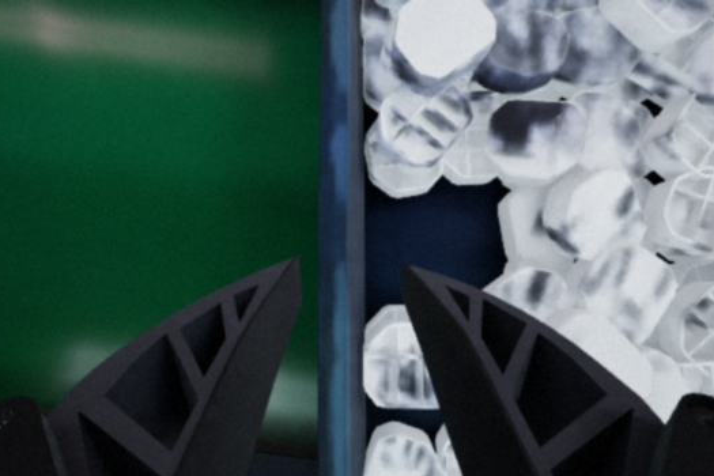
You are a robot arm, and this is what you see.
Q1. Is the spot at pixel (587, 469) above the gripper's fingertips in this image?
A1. No.

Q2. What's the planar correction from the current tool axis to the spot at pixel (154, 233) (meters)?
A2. Shift 0.119 m to the left and 0.041 m down.

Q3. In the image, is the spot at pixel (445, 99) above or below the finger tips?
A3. The spot at pixel (445, 99) appears above the finger tips in the image.

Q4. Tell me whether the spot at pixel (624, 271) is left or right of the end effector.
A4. Pretty sure it's right.

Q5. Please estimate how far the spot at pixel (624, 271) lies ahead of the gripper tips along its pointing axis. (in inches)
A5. 2.5 in more.

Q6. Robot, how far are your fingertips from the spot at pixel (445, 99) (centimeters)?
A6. 12.8 cm, roughly.

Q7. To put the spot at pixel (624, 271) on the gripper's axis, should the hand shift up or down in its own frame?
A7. In the end effector's frame, the vertical direction toward the spot at pixel (624, 271) is down.

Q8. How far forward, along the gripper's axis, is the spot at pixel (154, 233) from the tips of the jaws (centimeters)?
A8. Around 11.5 cm forward.

